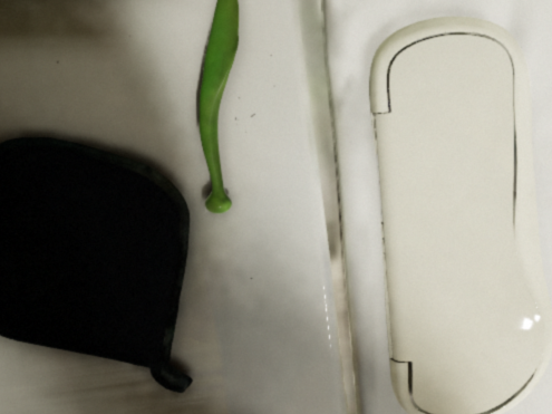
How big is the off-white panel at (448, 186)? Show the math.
True size ≈ 30.0 cm
Edge pixels: (430, 38), (476, 413)
Size in the image = √((476 − 430)² + (413 − 38)²) = 378 px
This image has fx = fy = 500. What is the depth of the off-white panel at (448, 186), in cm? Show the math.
Distance = focal length × true size / size in the image = 500 × 30.0 / 378 = 39.7 cm
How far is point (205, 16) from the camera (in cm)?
36.6
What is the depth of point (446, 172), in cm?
37.6
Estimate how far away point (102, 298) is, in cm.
37.7
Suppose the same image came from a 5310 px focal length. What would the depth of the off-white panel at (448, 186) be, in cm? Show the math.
Distance = focal length × true size / size in the image = 5310 × 30.0 / 378 = 421.4 cm
